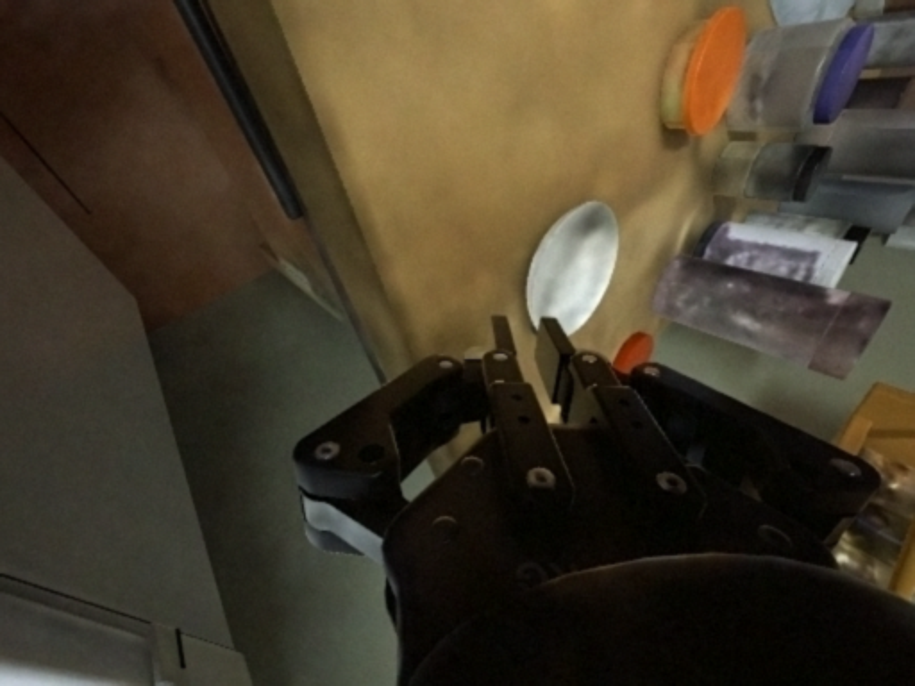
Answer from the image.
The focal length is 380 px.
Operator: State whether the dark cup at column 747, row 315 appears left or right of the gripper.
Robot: right
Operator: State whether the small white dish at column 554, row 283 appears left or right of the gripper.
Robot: right
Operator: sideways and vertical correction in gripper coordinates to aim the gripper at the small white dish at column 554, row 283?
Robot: 4.8 centimeters to the right, 1.7 centimeters down
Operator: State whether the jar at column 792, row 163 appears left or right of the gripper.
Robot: right
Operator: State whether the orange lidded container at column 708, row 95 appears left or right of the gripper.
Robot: right
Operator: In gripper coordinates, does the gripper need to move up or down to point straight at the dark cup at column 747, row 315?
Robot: down
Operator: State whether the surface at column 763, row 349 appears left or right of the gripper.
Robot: right
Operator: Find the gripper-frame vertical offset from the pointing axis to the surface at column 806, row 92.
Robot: 11.8 centimeters up
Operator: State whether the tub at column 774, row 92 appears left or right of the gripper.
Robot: right
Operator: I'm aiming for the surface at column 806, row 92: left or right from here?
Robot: right
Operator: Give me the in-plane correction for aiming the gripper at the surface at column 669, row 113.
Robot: 13.7 centimeters to the right, 9.9 centimeters up
